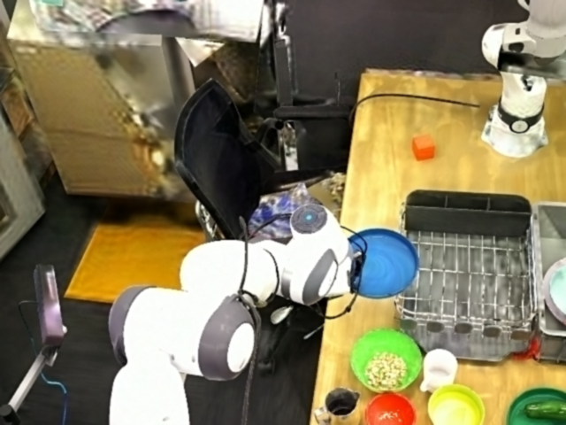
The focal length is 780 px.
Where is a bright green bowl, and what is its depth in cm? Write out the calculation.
Position in the image: (378, 340)
Opposite edges: (362, 336), (410, 383)
Span in the image = sqrt((410 - 362)^2 + (383 - 336)^2) = 67 px
Real span ≈ 15.0 cm
Distance = focal length * real span / span in the image = 780 * 15.0 / 67 = 174.6 cm
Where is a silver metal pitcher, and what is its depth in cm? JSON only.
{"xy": [341, 408], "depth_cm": 175.6}
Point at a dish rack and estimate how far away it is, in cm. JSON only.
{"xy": [470, 328], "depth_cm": 173.6}
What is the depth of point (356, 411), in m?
1.681
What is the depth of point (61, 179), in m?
3.282
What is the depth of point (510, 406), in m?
1.704
